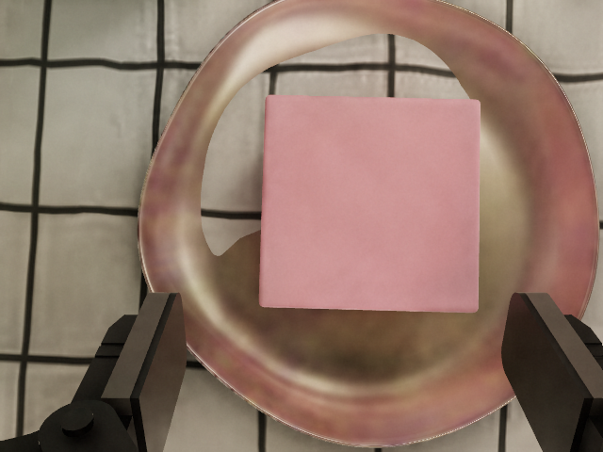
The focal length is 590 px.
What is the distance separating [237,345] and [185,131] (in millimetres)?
69

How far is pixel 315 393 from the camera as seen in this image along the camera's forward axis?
18.0cm

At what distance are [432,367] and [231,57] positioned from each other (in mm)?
115

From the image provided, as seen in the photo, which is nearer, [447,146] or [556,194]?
[447,146]

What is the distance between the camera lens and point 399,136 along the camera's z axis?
0.137 metres

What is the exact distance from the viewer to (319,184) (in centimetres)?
13.6

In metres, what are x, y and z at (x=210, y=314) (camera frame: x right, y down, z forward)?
(-0.028, 0.028, 0.182)

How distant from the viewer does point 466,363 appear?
0.593 feet

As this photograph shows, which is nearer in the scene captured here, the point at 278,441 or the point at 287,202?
the point at 287,202

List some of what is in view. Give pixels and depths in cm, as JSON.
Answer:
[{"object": "pink cube", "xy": [382, 242], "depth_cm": 13.5}]

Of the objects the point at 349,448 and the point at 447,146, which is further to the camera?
the point at 349,448

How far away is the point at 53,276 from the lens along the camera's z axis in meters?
0.188

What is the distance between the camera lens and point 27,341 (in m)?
0.186

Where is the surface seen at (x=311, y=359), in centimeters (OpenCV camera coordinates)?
(0.3, 4.2, 18.3)

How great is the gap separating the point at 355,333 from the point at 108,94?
111 millimetres

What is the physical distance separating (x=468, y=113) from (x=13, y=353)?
0.154m

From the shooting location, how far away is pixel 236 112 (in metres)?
0.187

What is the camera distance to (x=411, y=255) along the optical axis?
135 mm
